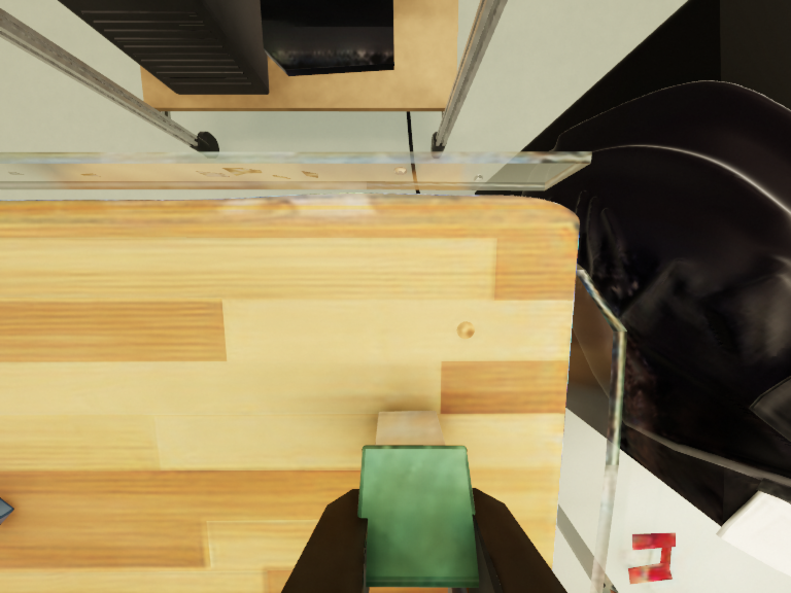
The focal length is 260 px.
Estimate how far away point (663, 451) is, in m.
0.245
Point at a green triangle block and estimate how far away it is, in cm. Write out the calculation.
Pixel: (430, 509)
Endpoints: (358, 516), (472, 516)
Apparent size = 472 - 358 = 114 px
Real size: about 2.9 cm
Distance = focal length * real size / apparent size = 260 * 2.9 / 114 = 6.6 cm
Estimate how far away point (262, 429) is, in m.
0.137
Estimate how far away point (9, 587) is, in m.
0.148
